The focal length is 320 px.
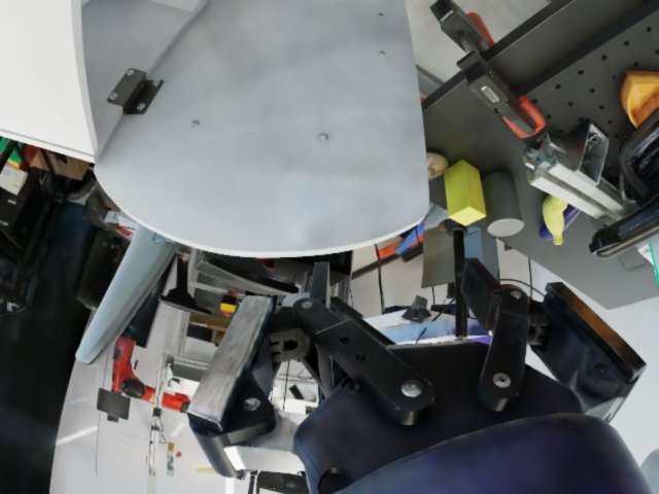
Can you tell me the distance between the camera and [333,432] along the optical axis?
0.069 metres

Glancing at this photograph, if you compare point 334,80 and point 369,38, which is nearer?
point 334,80

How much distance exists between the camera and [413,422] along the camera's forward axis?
2.70 inches

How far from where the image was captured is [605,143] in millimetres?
219

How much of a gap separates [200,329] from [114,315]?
1.137 m

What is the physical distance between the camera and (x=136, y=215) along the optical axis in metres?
0.184

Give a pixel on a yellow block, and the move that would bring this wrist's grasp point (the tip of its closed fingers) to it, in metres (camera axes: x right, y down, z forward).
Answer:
[467, 212], offset (0.105, -0.046, 0.132)

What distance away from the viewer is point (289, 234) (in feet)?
0.624

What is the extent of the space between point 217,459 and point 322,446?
0.099 ft

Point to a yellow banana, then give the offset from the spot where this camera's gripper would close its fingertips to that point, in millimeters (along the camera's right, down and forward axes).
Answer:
(555, 218), offset (257, -48, 172)

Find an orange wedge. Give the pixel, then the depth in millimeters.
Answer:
(640, 102), 166 millimeters

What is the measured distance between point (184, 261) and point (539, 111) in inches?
48.29

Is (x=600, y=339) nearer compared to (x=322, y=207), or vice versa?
(x=600, y=339)

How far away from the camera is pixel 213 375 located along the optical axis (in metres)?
0.078

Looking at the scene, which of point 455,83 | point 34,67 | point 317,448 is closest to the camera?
point 317,448

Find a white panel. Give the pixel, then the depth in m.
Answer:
(326, 169), 0.211 m

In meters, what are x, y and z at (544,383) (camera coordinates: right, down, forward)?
(0.063, 0.040, 0.074)

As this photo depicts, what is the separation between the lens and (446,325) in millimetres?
491

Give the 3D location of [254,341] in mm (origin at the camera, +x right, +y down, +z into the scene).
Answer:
(-23, 29, 94)

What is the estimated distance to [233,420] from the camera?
70 mm

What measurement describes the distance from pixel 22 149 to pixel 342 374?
151.5cm

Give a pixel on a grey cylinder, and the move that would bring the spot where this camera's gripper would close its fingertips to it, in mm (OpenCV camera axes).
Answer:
(509, 218), offset (153, -41, 129)
